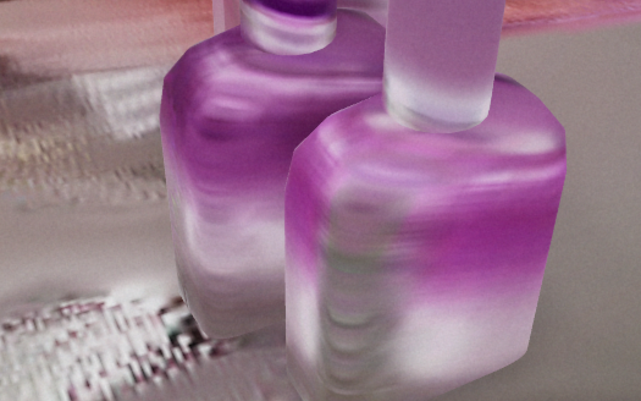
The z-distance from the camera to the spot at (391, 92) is 19 centimetres.
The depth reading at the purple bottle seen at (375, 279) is 20 centimetres.
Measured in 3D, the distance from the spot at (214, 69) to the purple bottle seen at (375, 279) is 6 centimetres.
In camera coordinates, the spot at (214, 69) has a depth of 21 centimetres.
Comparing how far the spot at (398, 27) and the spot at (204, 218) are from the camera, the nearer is the spot at (398, 27).
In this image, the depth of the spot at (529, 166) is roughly 20 centimetres.
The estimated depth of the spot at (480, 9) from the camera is 17 centimetres.
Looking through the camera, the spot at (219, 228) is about 22 centimetres away.
